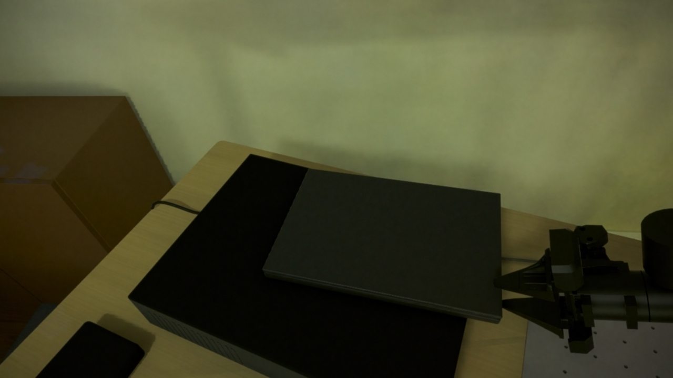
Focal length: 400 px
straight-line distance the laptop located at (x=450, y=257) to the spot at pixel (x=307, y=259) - 21.2 centimetres
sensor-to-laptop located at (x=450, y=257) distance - 58.7 centimetres
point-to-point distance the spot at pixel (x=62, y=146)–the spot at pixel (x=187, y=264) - 91.6 centimetres
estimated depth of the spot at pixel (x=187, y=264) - 64.1 centimetres
